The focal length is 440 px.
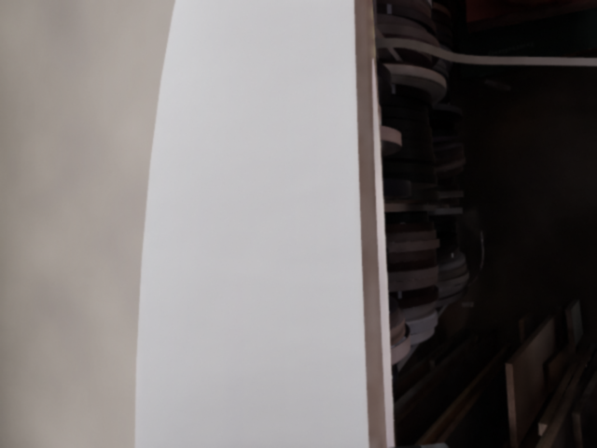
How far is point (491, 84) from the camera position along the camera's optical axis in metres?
1.743

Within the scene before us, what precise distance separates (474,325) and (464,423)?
2.343 feet

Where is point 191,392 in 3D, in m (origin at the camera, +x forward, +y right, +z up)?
(0.052, -0.013, -0.020)

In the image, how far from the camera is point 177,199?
0.057 metres

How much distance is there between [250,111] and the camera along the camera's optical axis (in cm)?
5.8

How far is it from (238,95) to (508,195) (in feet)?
6.193

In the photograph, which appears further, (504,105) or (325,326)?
(504,105)

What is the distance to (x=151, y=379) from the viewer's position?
0.174 ft

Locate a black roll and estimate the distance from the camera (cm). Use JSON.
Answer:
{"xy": [406, 115], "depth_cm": 102.0}

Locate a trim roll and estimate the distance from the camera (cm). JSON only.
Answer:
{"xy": [454, 279], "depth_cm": 150.3}

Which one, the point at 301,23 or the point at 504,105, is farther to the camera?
the point at 504,105

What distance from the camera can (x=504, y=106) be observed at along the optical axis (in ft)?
5.699

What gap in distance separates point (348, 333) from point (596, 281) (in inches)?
76.24

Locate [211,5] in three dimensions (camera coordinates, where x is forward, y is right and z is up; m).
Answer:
(0.067, -0.013, 0.033)

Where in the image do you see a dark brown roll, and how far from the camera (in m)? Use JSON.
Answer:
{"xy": [404, 255], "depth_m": 1.013}

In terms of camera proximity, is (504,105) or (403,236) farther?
(504,105)

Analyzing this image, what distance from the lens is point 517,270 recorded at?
1.742m

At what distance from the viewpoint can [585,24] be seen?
1570mm

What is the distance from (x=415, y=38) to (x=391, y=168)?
0.314 meters

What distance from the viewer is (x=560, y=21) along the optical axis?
1604 mm
